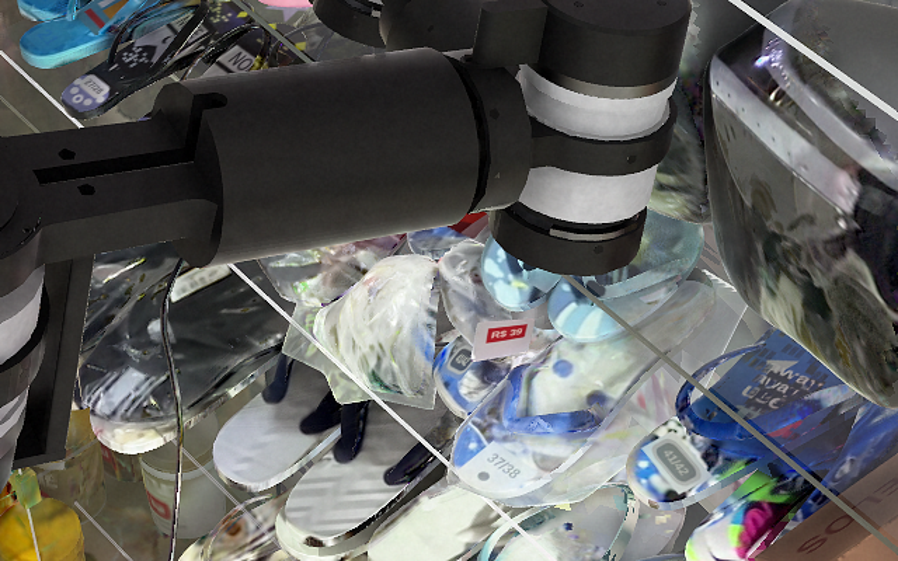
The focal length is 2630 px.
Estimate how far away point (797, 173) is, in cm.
143.7
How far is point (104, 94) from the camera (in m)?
2.09
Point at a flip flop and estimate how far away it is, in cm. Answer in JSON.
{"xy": [149, 429], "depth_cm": 229.2}
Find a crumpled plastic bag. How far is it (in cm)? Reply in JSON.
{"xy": [387, 342], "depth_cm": 189.0}
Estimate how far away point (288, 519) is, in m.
2.17
